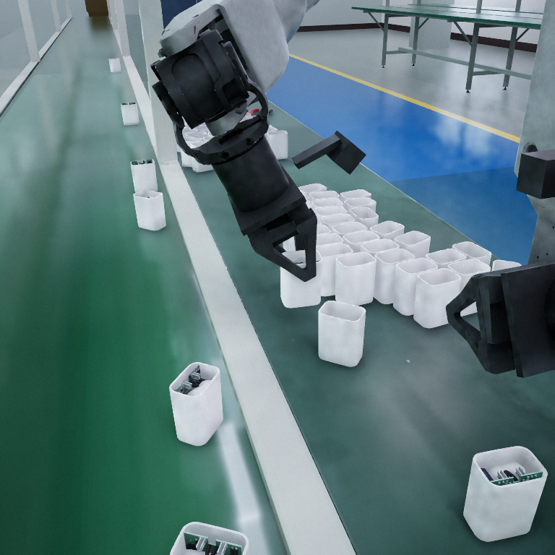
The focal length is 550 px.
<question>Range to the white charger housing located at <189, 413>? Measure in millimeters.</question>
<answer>448 millimeters</answer>
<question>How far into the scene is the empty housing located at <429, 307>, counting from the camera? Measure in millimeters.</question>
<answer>589 millimeters</answer>
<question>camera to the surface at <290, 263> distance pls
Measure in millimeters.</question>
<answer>557 millimeters</answer>
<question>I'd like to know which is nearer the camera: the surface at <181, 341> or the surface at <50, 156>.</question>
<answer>the surface at <181, 341></answer>
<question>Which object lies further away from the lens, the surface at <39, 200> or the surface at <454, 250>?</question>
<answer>the surface at <39, 200></answer>
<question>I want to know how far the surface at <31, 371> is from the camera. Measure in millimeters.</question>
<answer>560 millimeters</answer>
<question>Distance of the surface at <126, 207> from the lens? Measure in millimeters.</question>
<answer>962 millimeters</answer>
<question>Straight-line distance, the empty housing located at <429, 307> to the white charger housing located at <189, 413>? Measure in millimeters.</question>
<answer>283 millimeters</answer>
